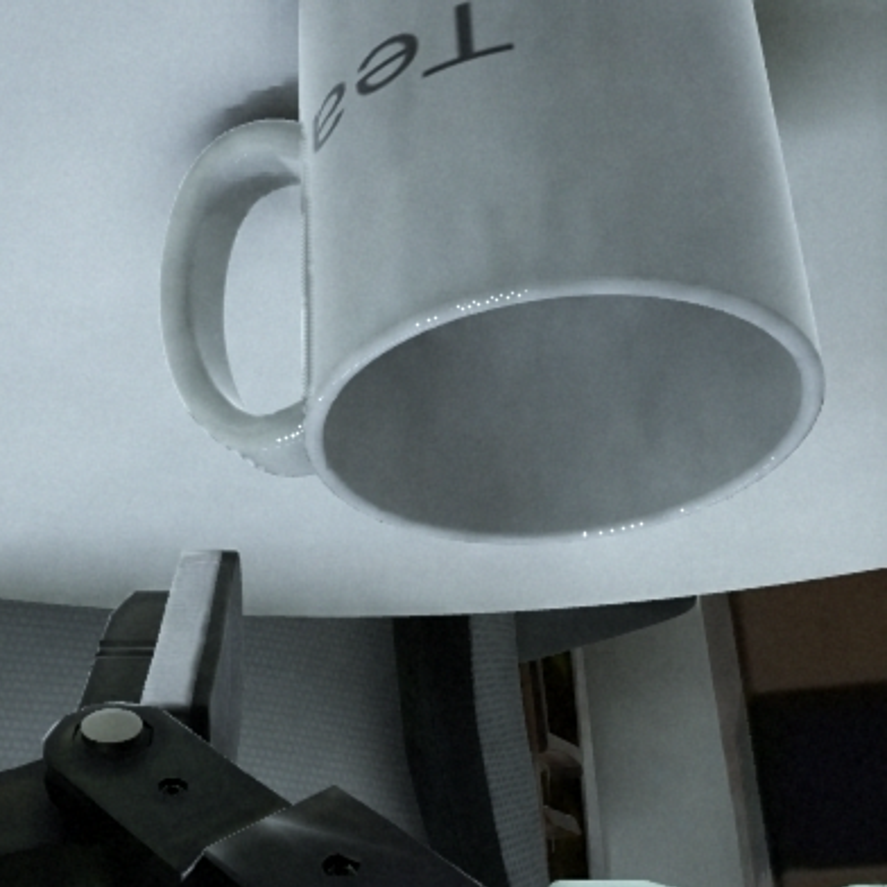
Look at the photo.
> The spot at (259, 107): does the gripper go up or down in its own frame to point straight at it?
up
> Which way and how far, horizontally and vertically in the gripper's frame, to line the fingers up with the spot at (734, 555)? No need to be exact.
11 cm right / 14 cm down
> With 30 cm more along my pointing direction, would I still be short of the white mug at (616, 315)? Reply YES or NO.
NO
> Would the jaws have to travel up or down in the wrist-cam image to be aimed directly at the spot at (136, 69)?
up
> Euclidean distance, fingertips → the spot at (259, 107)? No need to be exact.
roughly 16 cm
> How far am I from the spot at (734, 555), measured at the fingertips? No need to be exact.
roughly 34 cm
